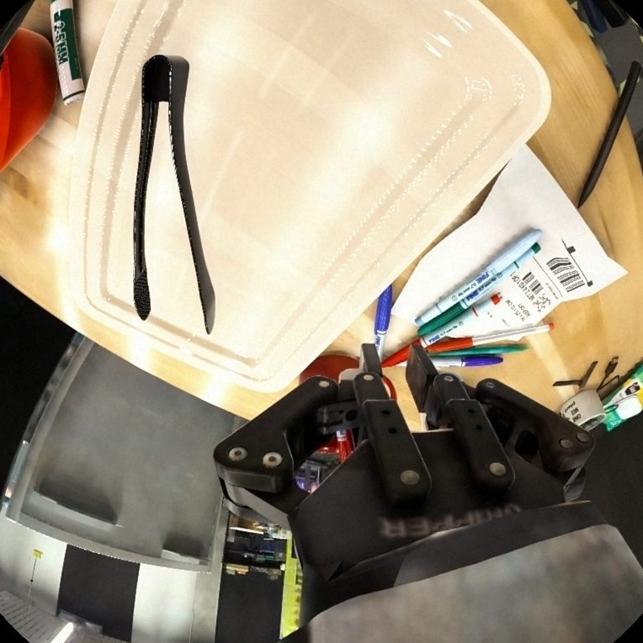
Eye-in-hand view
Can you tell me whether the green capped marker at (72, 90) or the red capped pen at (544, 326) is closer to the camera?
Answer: The green capped marker
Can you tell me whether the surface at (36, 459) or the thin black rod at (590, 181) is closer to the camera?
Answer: The thin black rod at (590, 181)
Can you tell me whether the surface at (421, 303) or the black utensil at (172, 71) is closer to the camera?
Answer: The black utensil at (172, 71)
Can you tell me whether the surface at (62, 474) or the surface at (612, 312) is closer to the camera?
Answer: The surface at (612, 312)
